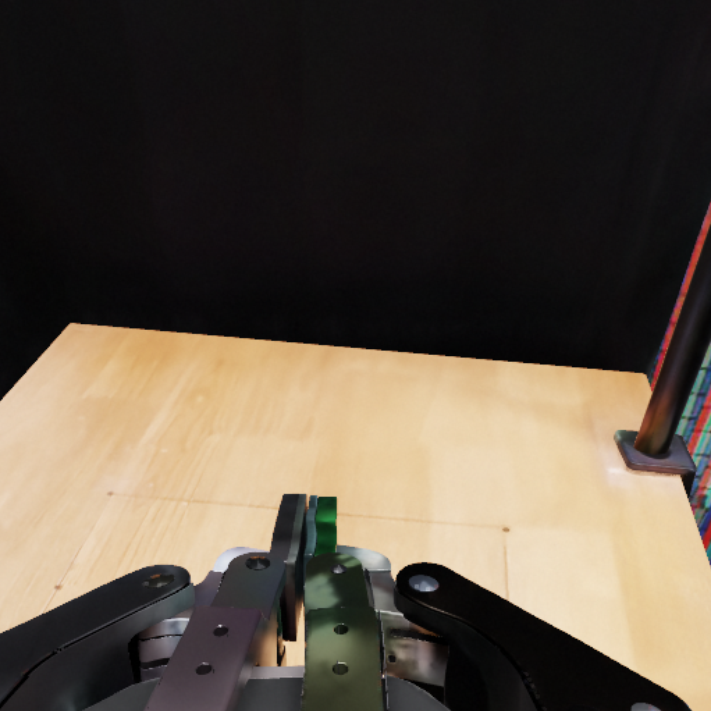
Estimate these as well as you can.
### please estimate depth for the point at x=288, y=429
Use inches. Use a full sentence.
Measured from the camera, the point at x=288, y=429 is 23.2 in away.

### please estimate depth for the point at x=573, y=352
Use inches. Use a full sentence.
Measured from the camera, the point at x=573, y=352 is 33.6 in away.

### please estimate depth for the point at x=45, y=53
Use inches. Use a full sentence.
Measured from the camera, the point at x=45, y=53 is 24.8 in away.

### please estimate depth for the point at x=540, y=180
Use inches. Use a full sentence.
Measured from the camera, the point at x=540, y=180 is 28.0 in away.

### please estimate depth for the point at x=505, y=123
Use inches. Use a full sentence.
Measured from the camera, the point at x=505, y=123 is 26.5 in away.

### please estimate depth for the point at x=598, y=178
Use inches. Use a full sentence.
Measured from the camera, the point at x=598, y=178 is 28.2 in away.

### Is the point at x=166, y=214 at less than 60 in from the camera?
yes

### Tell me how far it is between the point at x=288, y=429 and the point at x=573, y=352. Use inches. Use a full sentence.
distance from the point at x=288, y=429 to the point at x=573, y=352 is roughly 17.0 in

